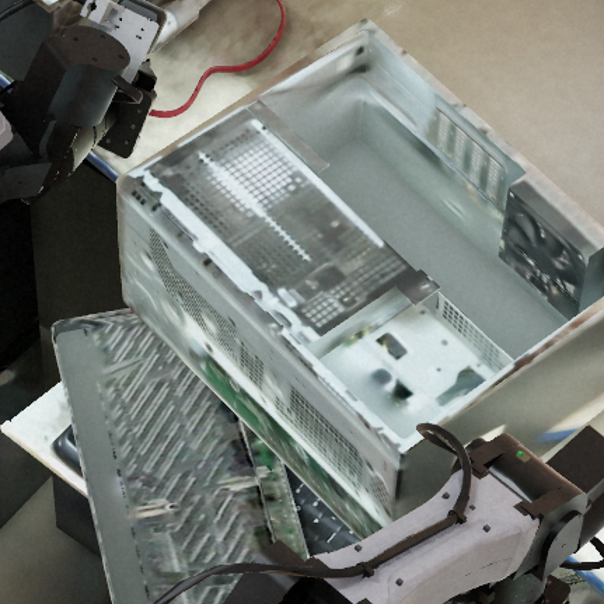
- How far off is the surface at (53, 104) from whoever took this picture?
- Approximately 2.21 metres.
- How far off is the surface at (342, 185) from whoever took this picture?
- Approximately 2.38 metres.
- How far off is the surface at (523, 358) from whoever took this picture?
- Approximately 2.10 metres.
